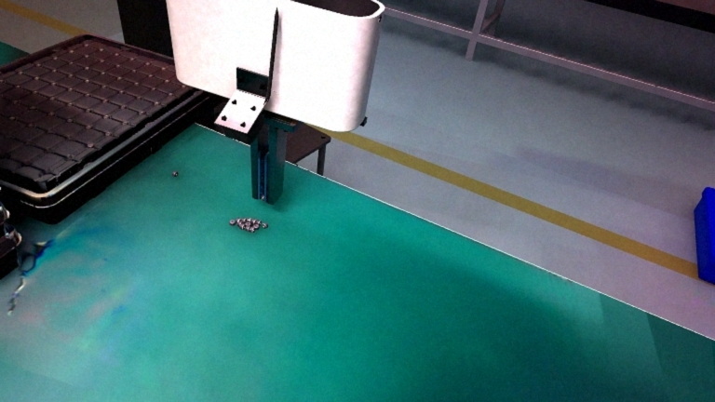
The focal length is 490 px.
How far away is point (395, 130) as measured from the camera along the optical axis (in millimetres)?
2002

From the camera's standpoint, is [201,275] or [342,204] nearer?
[201,275]

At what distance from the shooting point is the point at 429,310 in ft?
1.35

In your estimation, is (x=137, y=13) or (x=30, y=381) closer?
(x=30, y=381)

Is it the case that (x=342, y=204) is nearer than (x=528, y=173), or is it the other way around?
(x=342, y=204)

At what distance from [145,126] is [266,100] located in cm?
21.7

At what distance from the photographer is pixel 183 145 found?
55.2 cm

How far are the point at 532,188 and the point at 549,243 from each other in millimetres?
292

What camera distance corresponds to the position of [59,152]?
18.13 inches

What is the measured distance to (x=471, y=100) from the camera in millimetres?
2294

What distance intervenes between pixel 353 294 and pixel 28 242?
280mm

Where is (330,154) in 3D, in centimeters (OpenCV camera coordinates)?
(-9.8, -17.0, 181.2)

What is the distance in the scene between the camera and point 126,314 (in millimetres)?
375

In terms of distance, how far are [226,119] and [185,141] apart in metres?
0.22

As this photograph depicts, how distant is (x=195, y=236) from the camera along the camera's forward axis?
0.45 metres

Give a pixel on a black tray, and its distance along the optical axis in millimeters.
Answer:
[33,154], 452 millimeters

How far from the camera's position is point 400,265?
0.45 m

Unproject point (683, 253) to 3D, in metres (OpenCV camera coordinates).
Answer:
(1.074, 0.173, 1.617)
